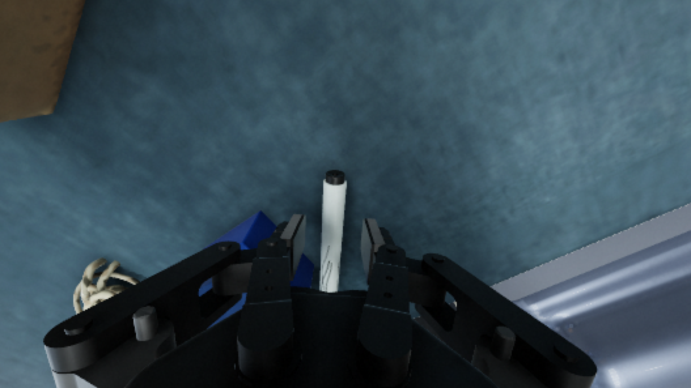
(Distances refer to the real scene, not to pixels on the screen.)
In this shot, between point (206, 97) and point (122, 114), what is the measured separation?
56mm

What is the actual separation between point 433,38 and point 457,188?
0.313 ft

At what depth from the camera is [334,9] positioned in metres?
0.14

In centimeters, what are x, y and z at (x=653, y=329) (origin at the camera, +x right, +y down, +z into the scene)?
(29.5, 13.0, 25.6)

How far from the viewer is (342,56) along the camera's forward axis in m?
0.15

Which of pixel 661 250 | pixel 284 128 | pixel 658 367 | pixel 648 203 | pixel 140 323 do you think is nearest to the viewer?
pixel 140 323

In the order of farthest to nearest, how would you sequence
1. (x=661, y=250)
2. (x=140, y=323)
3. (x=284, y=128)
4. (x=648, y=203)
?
(x=661, y=250) → (x=648, y=203) → (x=284, y=128) → (x=140, y=323)

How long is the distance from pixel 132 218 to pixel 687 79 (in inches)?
14.49

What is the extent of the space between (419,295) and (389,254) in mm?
21

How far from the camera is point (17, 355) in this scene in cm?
28.2

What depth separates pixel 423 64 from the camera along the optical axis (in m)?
0.15

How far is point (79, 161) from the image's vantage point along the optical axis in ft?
0.57

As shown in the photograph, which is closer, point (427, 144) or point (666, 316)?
point (427, 144)

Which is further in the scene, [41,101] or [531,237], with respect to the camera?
[531,237]

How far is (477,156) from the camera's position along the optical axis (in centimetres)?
17.3

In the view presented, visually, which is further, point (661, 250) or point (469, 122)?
point (661, 250)

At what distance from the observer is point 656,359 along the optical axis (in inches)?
9.66

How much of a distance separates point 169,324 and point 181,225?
146mm

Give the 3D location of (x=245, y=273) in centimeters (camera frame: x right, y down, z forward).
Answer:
(-4.1, 3.3, 10.6)

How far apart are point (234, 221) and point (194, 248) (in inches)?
1.86

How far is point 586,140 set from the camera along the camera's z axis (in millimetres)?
168

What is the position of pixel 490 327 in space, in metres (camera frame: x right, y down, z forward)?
(0.044, 0.040, 0.080)

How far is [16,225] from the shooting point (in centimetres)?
20.0
